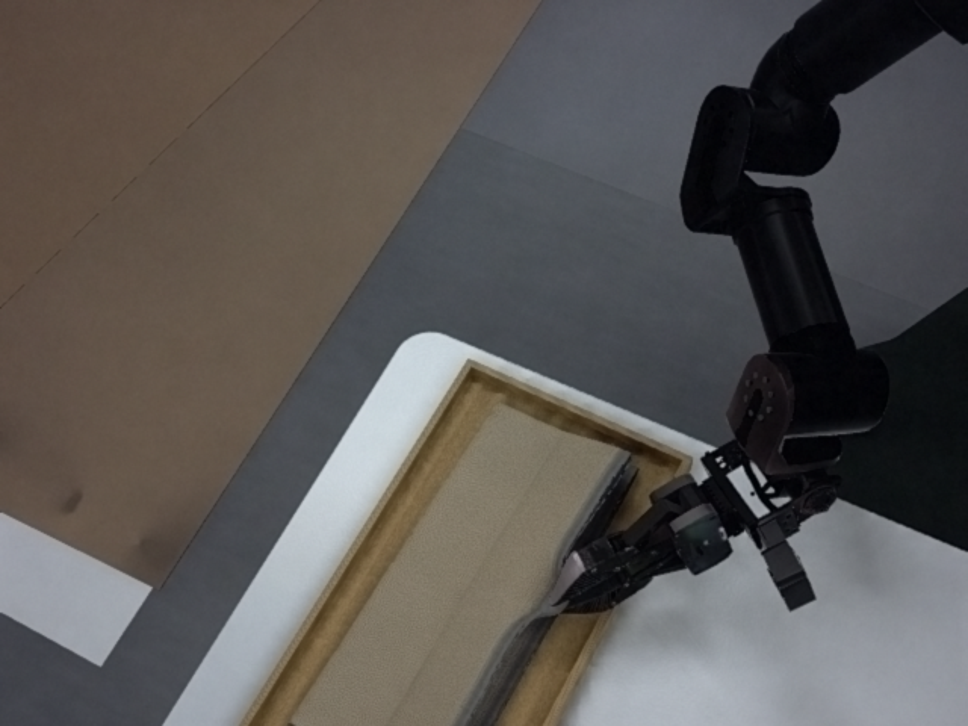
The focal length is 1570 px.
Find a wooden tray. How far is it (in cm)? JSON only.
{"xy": [347, 564], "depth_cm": 154.6}
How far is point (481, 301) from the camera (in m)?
2.65
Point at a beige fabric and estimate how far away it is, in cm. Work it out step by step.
Position in the image: (487, 570)
Edges: (399, 550), (541, 642)
Size in pixels = √((541 - 399)² + (642 - 550)²) = 169 px
Real size ≈ 16.8 cm
Distance = focal length × real size / size in pixels = 1570 × 16.8 / 169 = 156.1 cm
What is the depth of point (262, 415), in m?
2.56
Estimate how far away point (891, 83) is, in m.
2.85
